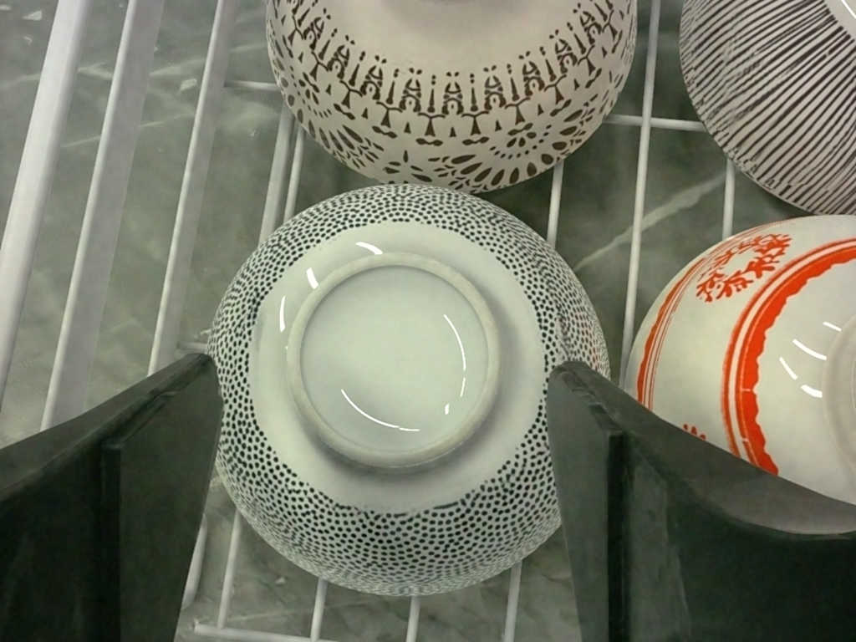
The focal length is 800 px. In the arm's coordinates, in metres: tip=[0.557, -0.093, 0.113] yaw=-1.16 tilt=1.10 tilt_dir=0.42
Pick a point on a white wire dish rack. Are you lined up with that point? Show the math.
White wire dish rack: at (124, 103)
Going straight down, the gripper lands at: (396, 374)
Error right in the picture ≈ -0.062 m
Error up in the picture ≈ 0.062 m
Picture right, in the arm's axes = (cos(yaw), sin(yaw)) = (cos(-1.16), sin(-1.16)) = (0.399, -0.917)
Picture up, in the arm's axes = (-sin(yaw), cos(yaw)) = (0.917, 0.399)
Move = error right × picture right + error up × picture up = -0.062 × (0.399, -0.917) + 0.062 × (0.917, 0.399) = (0.032, 0.082) m
Target = tip + move = (0.557, -0.093) + (0.032, 0.082) = (0.589, -0.011) m
Length of the move = √(0.032² + 0.082²) = 0.088 m
Lined up (within 0.02 m)? 0.088 ≥ 0.02, so no
